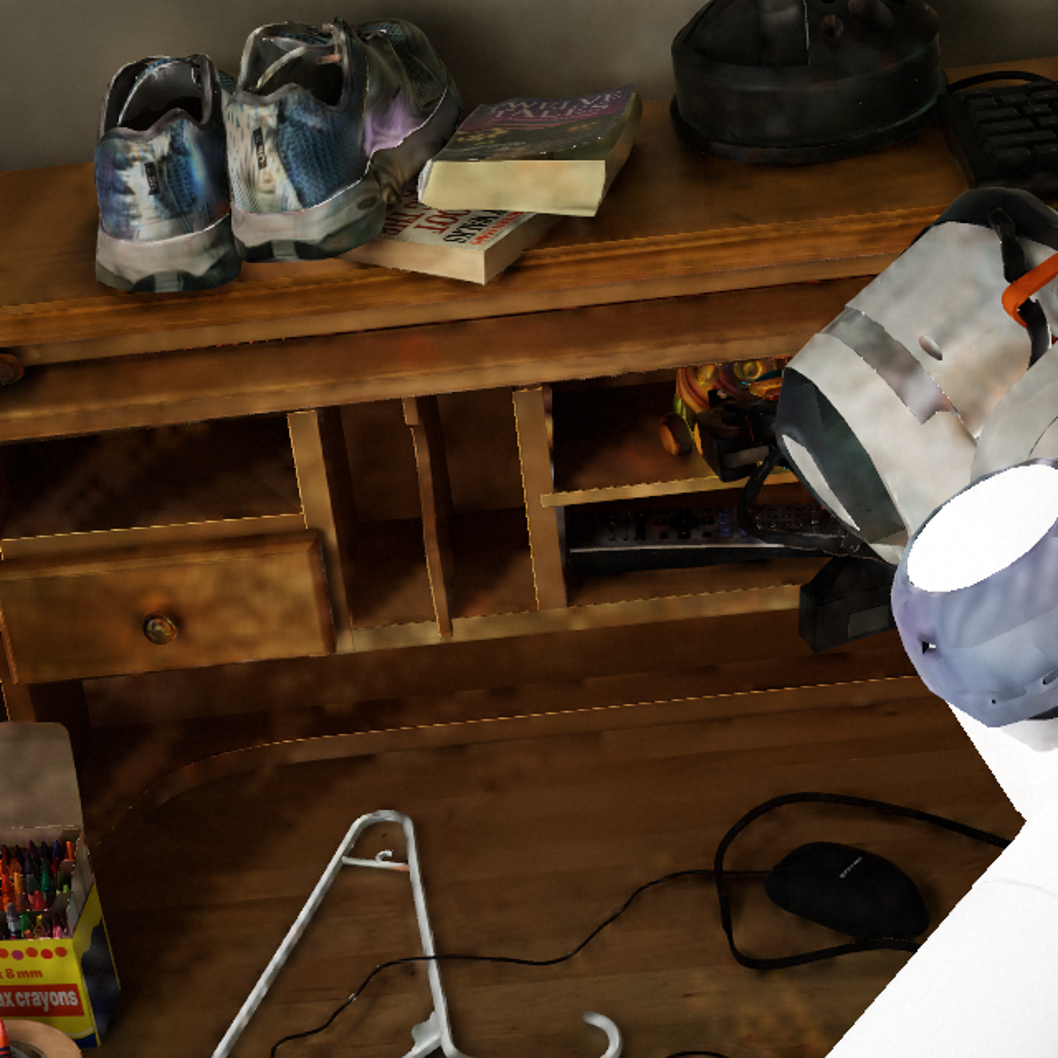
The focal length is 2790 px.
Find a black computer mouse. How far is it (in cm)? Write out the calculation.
Position in the image: (852, 895)
Edge pixels: (779, 863), (930, 920)
Apparent size = √((930 - 779)² + (920 - 863)²) = 161 px
Physical size ≈ 10.3 cm
Distance = focal length × physical size / apparent size = 2790 × 10.3 / 161 = 178.5 cm
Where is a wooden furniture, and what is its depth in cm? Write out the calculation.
Position in the image: (463, 344)
Edge pixels: (435, 325), (442, 393)
Apparent size = √((442 - 435)² + (393 - 325)²) = 68 px
Physical size ≈ 4.2 cm
Distance = focal length × physical size / apparent size = 2790 × 4.2 / 68 = 172.3 cm
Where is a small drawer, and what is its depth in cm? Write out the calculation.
Position in the image: (96, 635)
Edge pixels: (159, 543), (172, 669)
Apparent size = √((172 - 159)² + (669 - 543)²) = 127 px
Physical size ≈ 8.3 cm
Distance = focal length × physical size / apparent size = 2790 × 8.3 / 127 = 182.3 cm
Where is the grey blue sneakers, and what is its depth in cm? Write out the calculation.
Position in the image: (354, 103)
Edge pixels: (340, 16), (351, 249)
Apparent size = √((351 - 340)² + (249 - 16)²) = 233 px
Physical size ≈ 13.8 cm
Distance = focal length × physical size / apparent size = 2790 × 13.8 / 233 = 165.2 cm
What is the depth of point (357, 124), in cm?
159.4
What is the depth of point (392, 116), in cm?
163.6
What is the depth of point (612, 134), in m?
1.642
